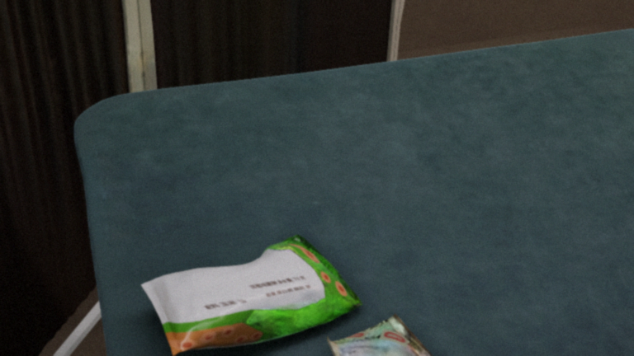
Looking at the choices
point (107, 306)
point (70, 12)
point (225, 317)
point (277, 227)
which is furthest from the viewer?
point (70, 12)

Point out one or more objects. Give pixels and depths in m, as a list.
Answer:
- bag [224,308]: 1.021 m

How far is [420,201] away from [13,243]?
1.811 ft

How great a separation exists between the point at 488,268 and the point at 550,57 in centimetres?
32.6

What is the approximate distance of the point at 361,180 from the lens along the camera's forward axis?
3.978 ft

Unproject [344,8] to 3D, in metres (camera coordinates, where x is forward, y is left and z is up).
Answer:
(1.874, -0.043, 0.262)

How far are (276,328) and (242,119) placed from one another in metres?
0.300

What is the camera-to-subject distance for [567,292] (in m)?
1.118

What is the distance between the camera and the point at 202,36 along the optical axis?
1659mm

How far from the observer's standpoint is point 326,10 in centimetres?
183.9

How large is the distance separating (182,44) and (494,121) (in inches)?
20.89

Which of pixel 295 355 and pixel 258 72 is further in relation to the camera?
pixel 258 72

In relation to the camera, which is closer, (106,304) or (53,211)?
(106,304)

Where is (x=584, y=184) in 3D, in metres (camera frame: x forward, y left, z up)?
(1.217, -0.268, -0.006)

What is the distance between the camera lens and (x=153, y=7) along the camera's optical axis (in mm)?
1557

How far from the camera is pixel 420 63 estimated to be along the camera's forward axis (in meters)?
1.341

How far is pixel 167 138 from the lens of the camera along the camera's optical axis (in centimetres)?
124.8

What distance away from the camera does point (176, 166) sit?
1.219 metres
